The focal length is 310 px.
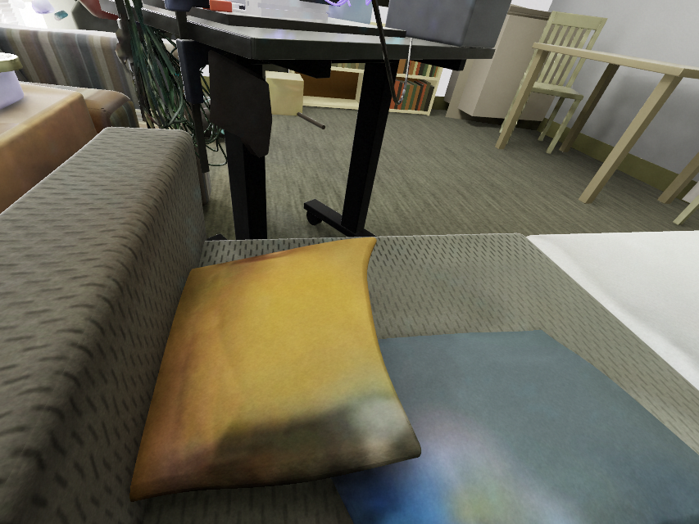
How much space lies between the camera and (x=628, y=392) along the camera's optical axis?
1.310ft

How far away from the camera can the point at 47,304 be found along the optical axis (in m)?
0.170

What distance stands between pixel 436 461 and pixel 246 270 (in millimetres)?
263

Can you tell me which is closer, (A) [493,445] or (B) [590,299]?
(A) [493,445]

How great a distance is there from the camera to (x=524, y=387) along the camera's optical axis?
31.5 centimetres

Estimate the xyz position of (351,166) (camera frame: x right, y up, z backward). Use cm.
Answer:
(0.1, 33.8, -109.3)

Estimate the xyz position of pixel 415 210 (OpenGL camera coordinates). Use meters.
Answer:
(0.339, 0.276, -1.656)

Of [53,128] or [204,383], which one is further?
[53,128]

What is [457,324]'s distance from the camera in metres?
0.442

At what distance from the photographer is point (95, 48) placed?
91.4 cm

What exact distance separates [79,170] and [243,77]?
0.959ft

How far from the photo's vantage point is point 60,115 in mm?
377

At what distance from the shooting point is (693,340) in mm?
502

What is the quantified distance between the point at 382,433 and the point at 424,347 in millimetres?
187

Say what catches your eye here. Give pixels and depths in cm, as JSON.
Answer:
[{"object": "yellow cushion", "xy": [303, 381], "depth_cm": 22.2}]

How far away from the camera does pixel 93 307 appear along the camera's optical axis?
177 millimetres

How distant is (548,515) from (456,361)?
5.46 inches

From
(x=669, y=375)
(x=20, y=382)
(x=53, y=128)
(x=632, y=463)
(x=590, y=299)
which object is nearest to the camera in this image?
(x=20, y=382)
